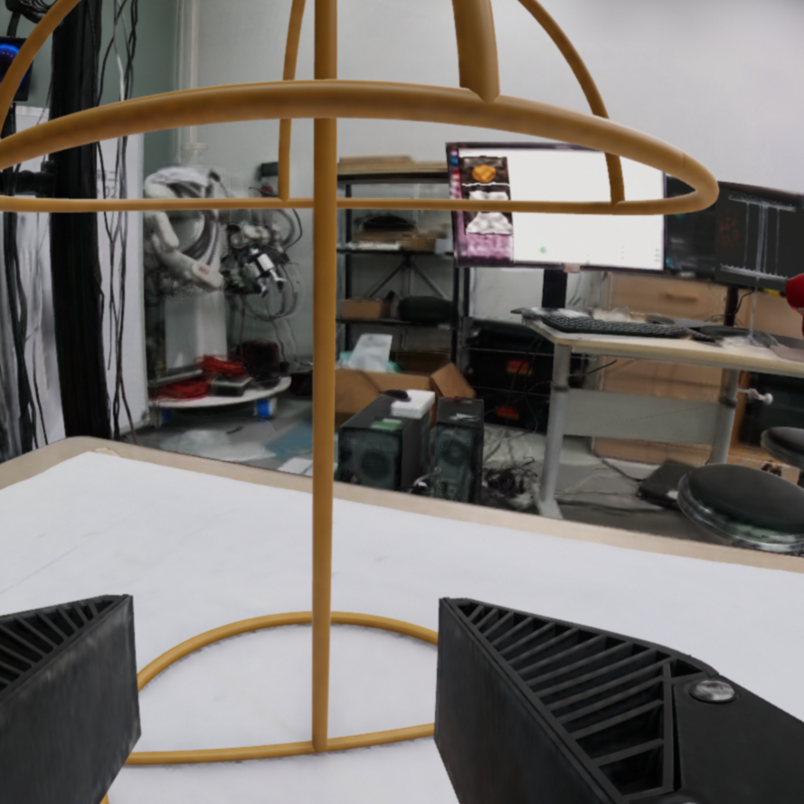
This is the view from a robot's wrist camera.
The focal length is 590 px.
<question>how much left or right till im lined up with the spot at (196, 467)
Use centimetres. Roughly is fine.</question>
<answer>From here, 10 centimetres to the left.</answer>
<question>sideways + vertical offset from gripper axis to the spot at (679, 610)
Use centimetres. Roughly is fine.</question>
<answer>Shift 18 centimetres to the right and 5 centimetres down.</answer>
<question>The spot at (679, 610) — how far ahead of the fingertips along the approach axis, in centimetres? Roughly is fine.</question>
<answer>That'd be 15 centimetres.</answer>
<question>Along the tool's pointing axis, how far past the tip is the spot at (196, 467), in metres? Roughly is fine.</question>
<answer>Around 0.41 metres forward.</answer>
